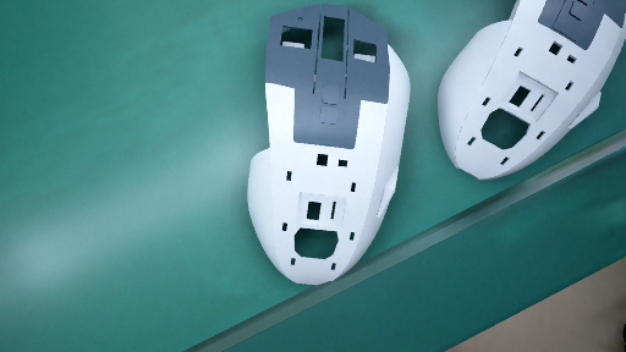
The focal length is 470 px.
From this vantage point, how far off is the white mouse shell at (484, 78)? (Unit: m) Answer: 0.188 m
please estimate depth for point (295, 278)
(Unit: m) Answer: 0.200 m
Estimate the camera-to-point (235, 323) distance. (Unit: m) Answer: 0.202 m
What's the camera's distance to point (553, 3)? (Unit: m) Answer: 0.178 m
